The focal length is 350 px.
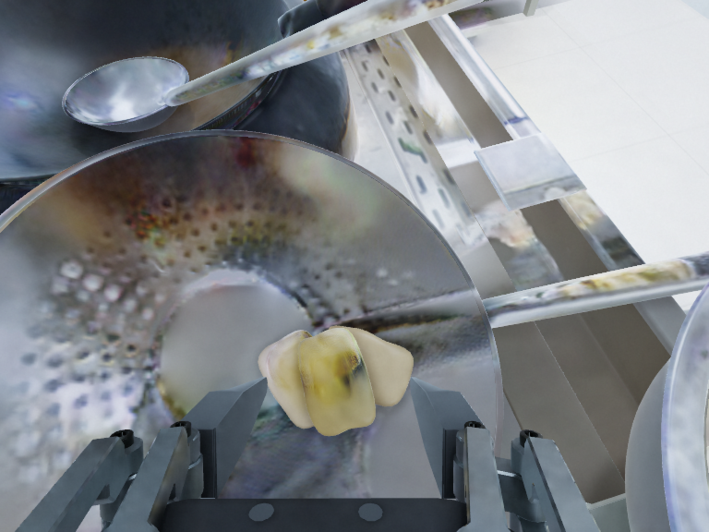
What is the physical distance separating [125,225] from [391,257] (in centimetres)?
19.4

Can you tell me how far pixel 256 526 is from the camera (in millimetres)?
61

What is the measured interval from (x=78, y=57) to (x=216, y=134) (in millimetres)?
298

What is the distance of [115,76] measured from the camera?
1.247ft

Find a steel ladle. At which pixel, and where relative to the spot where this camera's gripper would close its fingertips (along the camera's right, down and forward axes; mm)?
(129, 92), offset (-241, -244, 227)

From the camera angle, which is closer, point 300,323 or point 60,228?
point 60,228

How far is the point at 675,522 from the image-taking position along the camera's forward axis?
0.367 feet

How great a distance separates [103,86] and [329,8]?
0.855 feet

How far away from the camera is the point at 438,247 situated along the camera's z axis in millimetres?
278

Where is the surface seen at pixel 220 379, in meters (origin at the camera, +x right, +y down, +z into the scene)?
(-0.106, 0.089, 0.276)

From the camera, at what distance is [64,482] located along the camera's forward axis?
0.06 meters

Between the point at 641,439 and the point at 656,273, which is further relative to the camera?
the point at 656,273

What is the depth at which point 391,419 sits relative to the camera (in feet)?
0.86

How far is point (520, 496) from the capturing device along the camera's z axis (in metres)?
0.09

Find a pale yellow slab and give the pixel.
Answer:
(342, 375)

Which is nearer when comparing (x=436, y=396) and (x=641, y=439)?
(x=436, y=396)

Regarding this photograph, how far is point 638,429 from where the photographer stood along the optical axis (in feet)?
0.58

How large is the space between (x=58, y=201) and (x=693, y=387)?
302mm

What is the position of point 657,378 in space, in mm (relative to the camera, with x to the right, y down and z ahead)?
(162, 60, 186)
